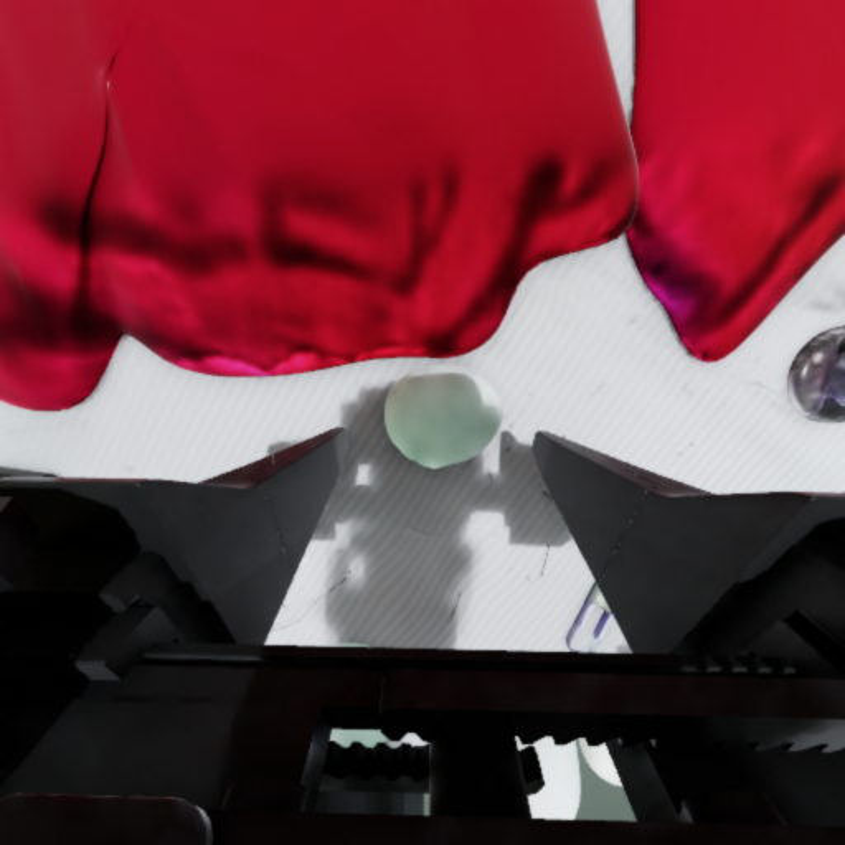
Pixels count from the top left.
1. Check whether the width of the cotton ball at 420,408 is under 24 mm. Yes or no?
no
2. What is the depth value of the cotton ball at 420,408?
118 mm
